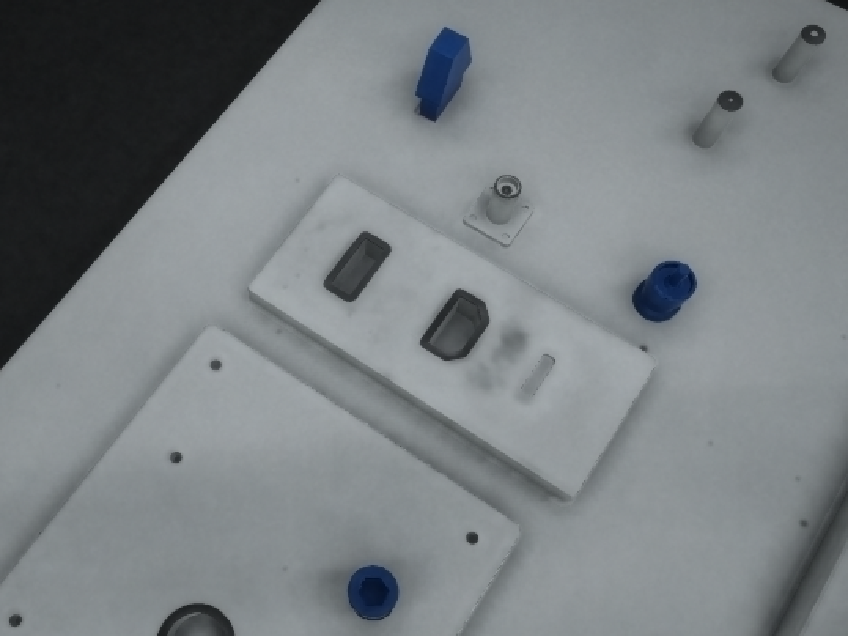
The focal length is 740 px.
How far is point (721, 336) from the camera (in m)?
0.231
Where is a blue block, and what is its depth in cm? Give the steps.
Position in the image: (439, 71)
Opposite edges: (421, 116), (459, 34)
Apparent span = √((459 - 421)² + (116 - 34)²) = 90 px
True span ≈ 2.9 cm
Distance from the camera = focal length × true span / apparent span = 740 × 2.9 / 90 = 23.8 cm
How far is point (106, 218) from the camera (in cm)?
25.7
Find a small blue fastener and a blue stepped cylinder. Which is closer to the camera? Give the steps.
Small blue fastener: at (367, 586), depth ≈ 19.0 cm
Blue stepped cylinder: at (666, 282), depth ≈ 22.1 cm
Depths: 19.0 < 22.1
Closer to the camera: small blue fastener
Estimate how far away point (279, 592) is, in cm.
20.4
